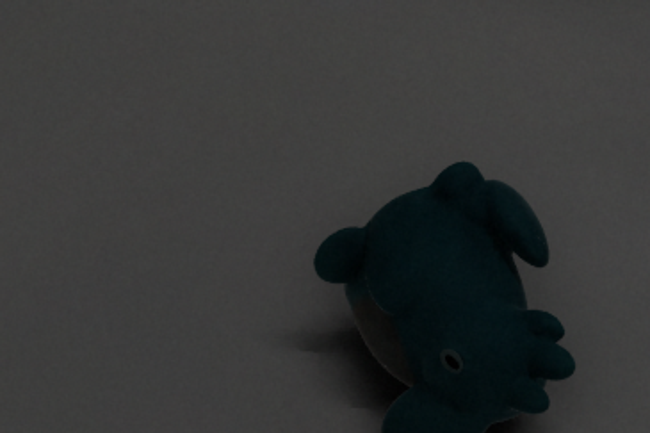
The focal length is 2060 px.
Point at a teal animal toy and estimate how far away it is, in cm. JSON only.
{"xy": [455, 326], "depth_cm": 55.4}
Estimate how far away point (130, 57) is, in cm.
68.1
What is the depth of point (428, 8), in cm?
70.2
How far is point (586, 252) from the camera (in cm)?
62.5
